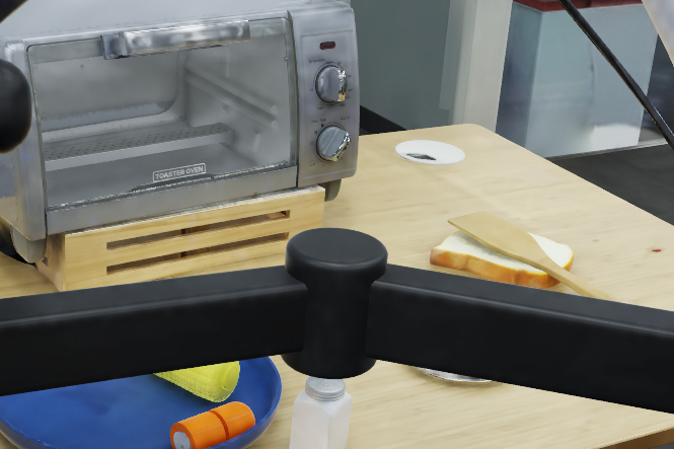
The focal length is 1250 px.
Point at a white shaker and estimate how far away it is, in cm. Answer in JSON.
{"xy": [309, 437], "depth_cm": 96.8}
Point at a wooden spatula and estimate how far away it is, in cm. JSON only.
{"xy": [497, 233], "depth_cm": 133.9}
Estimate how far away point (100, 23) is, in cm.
116.2
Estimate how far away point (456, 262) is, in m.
1.323
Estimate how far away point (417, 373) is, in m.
1.124
